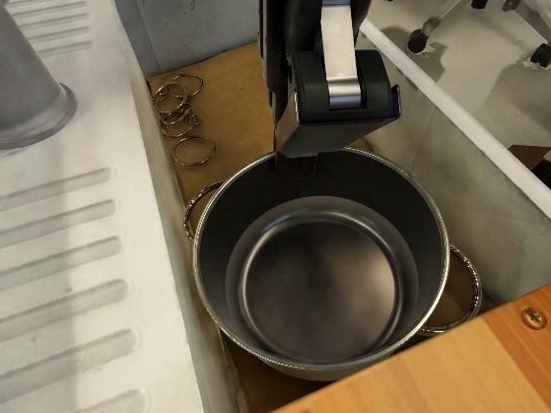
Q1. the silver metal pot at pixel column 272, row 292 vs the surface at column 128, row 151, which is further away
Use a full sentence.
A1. Between the silver metal pot at pixel column 272, row 292 and the surface at column 128, row 151, the one lying at greater depth is the silver metal pot at pixel column 272, row 292.

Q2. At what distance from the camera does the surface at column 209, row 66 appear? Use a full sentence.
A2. Measured from the camera, the surface at column 209, row 66 is 350 mm away.

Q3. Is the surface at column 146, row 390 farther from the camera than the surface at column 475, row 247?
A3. no

